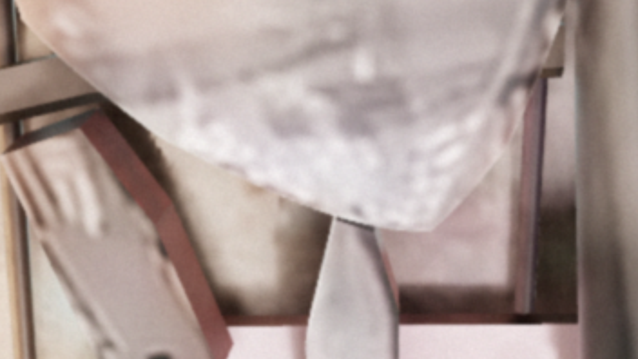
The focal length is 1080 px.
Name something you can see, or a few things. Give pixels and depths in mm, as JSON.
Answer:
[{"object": "red handled cutters", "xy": [82, 218], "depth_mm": 135}, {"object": "metal strip", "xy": [33, 87], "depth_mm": 135}]

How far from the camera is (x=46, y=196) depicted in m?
0.14

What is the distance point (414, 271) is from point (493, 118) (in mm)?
32

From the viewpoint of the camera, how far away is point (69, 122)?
135 mm

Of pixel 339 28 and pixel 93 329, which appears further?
pixel 93 329

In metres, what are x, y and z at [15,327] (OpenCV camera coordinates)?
(-0.041, 0.020, 0.151)

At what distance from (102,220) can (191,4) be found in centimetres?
3.0

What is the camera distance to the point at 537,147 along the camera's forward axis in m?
0.14

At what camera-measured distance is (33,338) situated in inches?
6.00

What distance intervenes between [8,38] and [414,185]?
2.08 inches

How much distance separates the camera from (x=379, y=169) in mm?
126

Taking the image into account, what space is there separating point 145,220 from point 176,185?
1.3cm

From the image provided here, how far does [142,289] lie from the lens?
138mm

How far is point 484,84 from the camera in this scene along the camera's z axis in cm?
12.3

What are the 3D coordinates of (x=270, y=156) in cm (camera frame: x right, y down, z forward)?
(-0.6, -0.3, 12.7)

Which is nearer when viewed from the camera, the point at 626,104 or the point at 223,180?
the point at 626,104

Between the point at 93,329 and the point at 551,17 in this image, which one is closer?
the point at 551,17

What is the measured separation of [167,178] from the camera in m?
0.14
